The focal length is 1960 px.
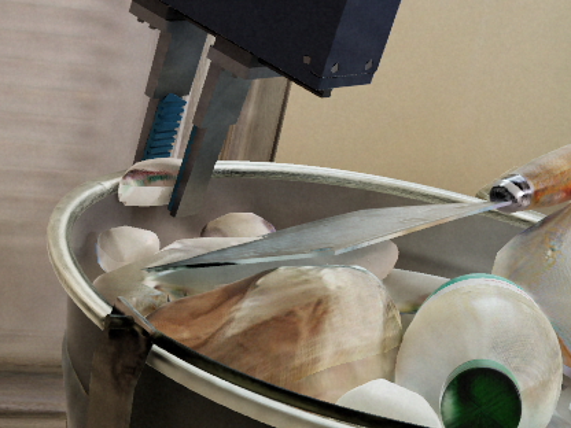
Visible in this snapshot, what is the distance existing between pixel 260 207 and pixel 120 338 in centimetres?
25.8

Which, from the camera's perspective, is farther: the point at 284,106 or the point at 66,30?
the point at 284,106

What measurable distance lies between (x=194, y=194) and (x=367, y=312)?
180 millimetres

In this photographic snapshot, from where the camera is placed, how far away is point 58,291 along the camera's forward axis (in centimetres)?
107.4

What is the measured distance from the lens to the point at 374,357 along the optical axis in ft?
2.604

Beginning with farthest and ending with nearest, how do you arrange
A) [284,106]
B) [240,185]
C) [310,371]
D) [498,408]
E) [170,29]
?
[284,106]
[240,185]
[170,29]
[310,371]
[498,408]

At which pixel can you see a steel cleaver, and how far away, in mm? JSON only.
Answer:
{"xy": [323, 238], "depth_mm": 882}

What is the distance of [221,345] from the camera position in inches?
31.46

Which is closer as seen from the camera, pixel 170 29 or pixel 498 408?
pixel 498 408

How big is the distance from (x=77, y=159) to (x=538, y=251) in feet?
0.849

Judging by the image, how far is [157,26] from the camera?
92.4 centimetres

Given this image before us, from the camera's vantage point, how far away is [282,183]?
100.9cm

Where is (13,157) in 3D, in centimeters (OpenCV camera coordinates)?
(-14.4, -3.0, 103.6)

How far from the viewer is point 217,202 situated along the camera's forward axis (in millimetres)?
991

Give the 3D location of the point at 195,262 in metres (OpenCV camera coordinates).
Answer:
(-0.039, 0.021, 0.856)

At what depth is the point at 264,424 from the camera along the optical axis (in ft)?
2.431

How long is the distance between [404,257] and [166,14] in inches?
7.85

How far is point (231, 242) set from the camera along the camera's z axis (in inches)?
36.12
